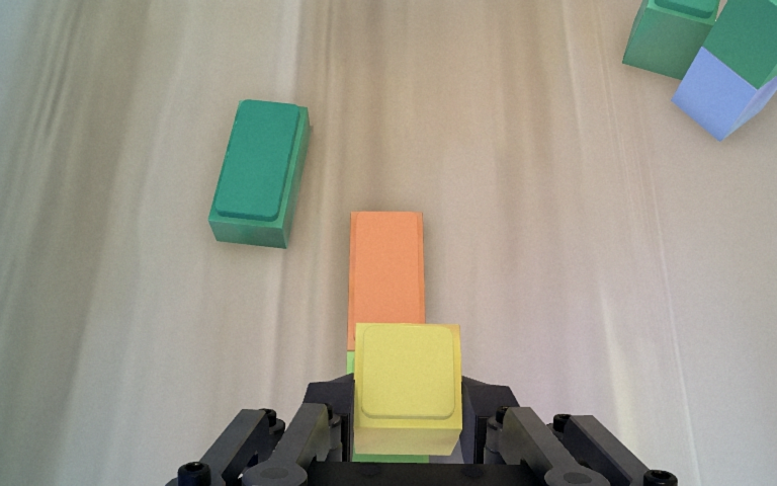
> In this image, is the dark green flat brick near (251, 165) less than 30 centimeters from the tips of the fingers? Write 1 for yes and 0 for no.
1
